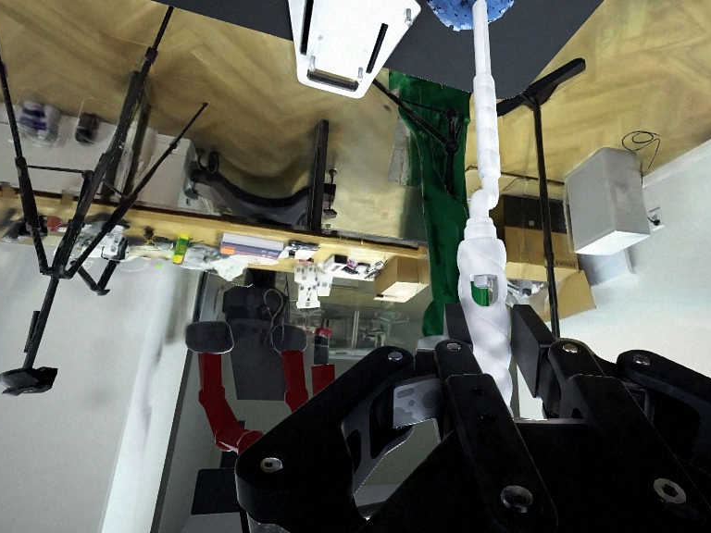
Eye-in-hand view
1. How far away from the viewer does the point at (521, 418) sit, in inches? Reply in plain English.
The camera is separated from the point at (521, 418) by 3.5 inches.
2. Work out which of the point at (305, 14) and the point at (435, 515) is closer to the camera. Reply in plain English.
Between the point at (305, 14) and the point at (435, 515), the one closer to the camera is the point at (435, 515).
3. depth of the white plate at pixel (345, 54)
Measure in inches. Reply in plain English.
From the lens, the white plate at pixel (345, 54) is about 24.7 inches away.
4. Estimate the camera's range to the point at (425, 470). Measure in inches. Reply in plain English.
The z-distance from the camera to the point at (425, 470) is 3.0 inches.
